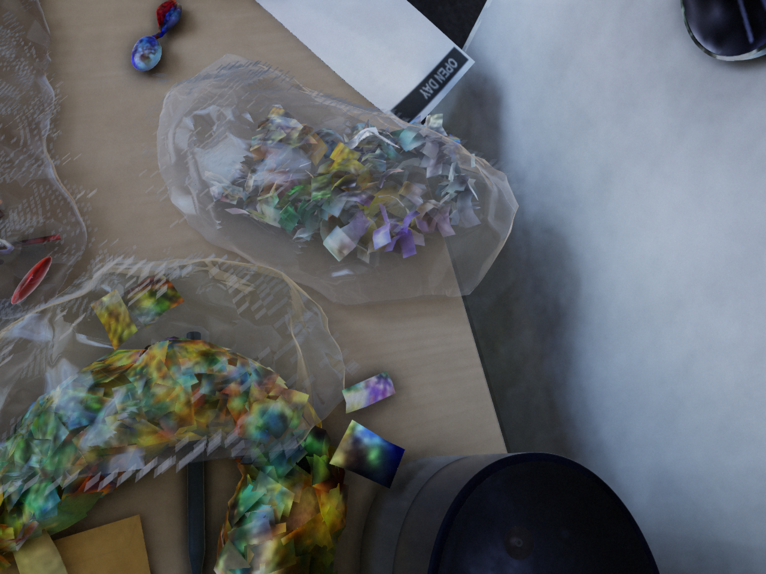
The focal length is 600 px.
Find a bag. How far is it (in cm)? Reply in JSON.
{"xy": [404, 235], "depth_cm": 35.7}
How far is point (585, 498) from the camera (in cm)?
23.7
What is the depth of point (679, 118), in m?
0.33
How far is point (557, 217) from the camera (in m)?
0.46
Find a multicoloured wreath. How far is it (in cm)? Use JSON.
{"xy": [94, 376], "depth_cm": 28.2}
